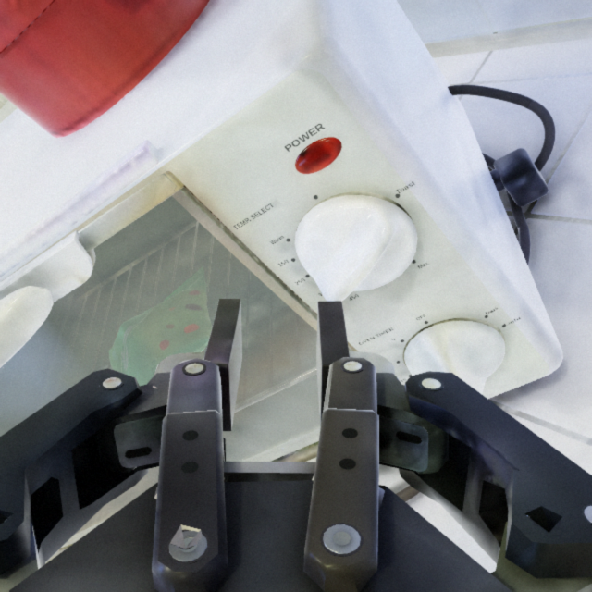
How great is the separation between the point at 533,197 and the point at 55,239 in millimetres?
262

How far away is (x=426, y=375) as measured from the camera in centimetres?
15.8

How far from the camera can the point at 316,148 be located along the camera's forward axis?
0.200m

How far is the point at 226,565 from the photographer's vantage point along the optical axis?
0.106 meters

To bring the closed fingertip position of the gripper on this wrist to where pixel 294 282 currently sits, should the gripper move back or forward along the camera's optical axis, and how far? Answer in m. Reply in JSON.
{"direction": "forward", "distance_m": 0.035}

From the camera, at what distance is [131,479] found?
0.521ft

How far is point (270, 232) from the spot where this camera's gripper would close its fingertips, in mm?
38

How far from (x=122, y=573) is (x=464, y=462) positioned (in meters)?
0.083

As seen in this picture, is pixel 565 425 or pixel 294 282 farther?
pixel 565 425

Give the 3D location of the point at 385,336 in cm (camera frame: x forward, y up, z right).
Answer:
(26.2, -1.6, 3.6)

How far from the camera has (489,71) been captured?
481 millimetres

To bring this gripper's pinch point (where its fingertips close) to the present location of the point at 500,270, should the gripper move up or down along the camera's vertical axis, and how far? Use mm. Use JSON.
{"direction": "up", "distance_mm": 20}

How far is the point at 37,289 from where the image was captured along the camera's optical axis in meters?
0.230

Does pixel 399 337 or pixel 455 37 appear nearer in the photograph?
pixel 399 337

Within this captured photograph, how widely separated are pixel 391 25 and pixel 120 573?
27.7 centimetres

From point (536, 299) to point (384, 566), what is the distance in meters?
0.205

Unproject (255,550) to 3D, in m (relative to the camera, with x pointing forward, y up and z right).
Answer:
(0.112, -0.043, -0.007)

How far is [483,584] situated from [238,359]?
0.101m

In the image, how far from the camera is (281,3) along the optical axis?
0.717ft

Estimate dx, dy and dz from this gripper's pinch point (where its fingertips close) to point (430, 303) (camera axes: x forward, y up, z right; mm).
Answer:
(43, 8, 57)

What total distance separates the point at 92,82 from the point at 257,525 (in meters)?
0.214

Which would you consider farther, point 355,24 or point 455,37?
point 455,37

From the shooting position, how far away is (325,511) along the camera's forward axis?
11.2 cm

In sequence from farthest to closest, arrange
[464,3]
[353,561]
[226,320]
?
1. [464,3]
2. [226,320]
3. [353,561]

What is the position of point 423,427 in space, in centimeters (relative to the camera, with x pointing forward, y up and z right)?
(15.2, -3.0, 2.9)

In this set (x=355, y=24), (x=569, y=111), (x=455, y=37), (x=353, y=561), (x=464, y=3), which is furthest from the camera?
(x=455, y=37)

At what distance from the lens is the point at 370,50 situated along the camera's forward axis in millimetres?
228
